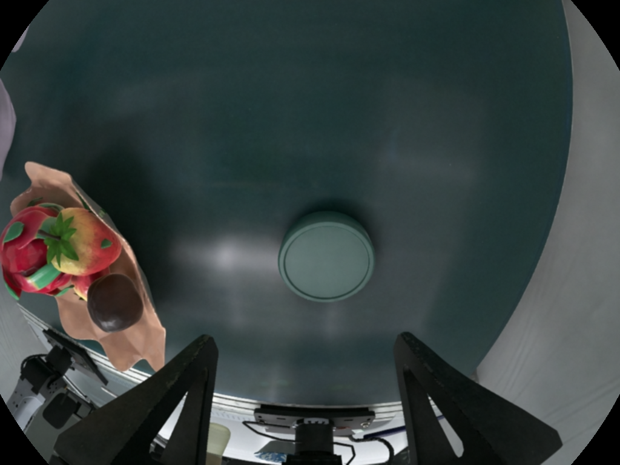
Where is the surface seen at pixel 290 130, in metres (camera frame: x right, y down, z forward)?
(-0.013, -0.072, 0.158)

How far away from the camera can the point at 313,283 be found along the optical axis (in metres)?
0.189

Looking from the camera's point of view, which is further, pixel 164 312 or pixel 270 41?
pixel 164 312

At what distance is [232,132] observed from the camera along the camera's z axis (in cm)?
15.9

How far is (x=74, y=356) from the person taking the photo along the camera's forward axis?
30.7 centimetres

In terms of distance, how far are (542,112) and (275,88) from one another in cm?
25.0

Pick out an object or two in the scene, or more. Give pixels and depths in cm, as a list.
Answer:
- strawberry [64, 243]: 10.7 cm
- dark purple fruit [112, 299]: 16.2 cm

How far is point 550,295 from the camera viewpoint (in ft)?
0.695

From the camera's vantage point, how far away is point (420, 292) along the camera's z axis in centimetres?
21.4

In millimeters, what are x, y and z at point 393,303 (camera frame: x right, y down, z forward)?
(82, 70, 220)

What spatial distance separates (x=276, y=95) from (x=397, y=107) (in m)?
0.086

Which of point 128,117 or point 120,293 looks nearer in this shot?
point 128,117

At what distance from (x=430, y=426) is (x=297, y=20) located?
0.239m

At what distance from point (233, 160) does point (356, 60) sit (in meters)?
0.115

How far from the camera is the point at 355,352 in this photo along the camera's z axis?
0.824 feet

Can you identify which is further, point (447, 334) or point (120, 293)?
point (447, 334)

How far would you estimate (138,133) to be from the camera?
15.6 cm

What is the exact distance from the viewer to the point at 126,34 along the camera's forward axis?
0.115 metres
